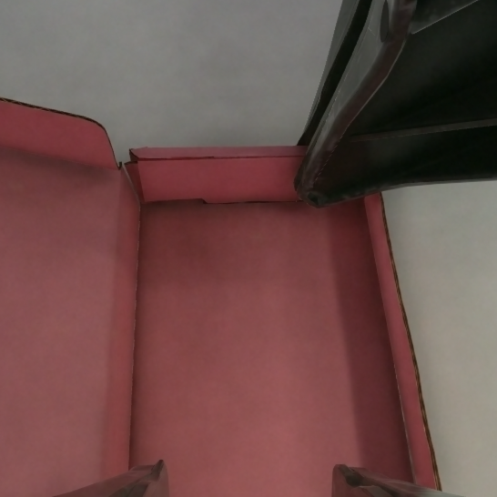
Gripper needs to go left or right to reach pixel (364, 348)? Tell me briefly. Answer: Pixel (364, 348) is positioned to the gripper's right.
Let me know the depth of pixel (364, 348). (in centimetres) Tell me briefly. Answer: The depth of pixel (364, 348) is 19.2 centimeters.
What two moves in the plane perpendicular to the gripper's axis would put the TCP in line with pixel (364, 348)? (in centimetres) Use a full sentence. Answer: It's 3.8 centimeters right and 3.6 centimeters down in the gripper's frame.
